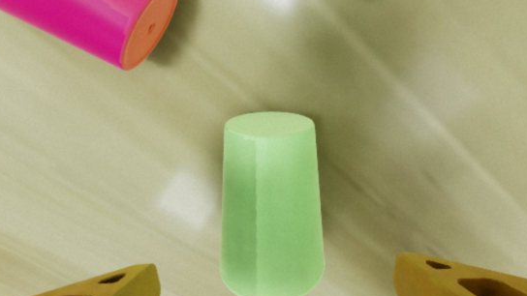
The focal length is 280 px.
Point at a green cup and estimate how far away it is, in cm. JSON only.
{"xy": [284, 208], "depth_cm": 12.0}
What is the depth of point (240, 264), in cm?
13.1
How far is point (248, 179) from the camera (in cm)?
11.7
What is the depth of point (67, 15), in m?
0.091
